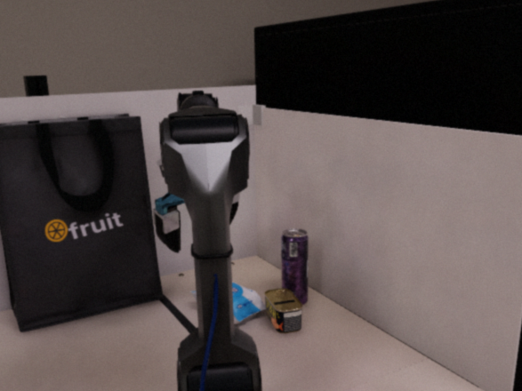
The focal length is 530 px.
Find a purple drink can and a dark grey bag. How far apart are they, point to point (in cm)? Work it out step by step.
Purple drink can: pixel (294, 249), depth ≈ 107.0 cm
Dark grey bag: pixel (91, 229), depth ≈ 106.6 cm
Difference across the image ≈ 41.5 cm
Depth difference = 107.0 - 106.6 = 0.4 cm
Total distance = √(difference across the image² + depth difference²) = √(41.5² + 0.4²) = 41.5 cm
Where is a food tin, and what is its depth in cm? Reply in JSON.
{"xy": [279, 300], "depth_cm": 103.0}
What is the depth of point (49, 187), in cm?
101.5
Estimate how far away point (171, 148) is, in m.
0.562
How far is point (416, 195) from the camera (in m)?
0.875
